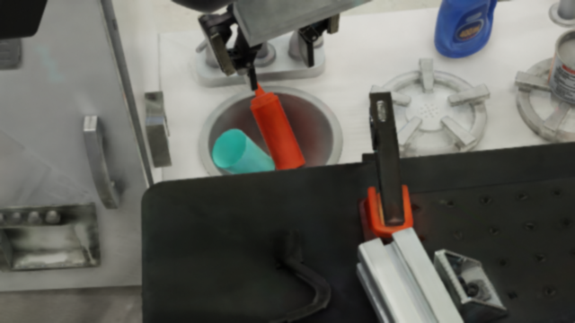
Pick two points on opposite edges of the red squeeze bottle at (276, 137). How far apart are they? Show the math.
Actual size: about 3.4 cm
Edge pixels: (265, 142), (291, 131)
Apparent size = sqrt((291 - 265)^2 + (142 - 131)^2) = 28 px
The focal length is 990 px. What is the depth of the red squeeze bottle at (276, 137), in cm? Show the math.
Distance = focal length * actual size / apparent size = 990 * 3.4 / 28 = 120.2 cm
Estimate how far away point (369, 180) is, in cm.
72.2
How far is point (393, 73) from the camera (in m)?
1.20
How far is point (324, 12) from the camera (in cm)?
84.0
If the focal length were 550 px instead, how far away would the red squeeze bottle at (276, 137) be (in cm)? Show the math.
Distance = focal length * actual size / apparent size = 550 * 3.4 / 28 = 66.8 cm
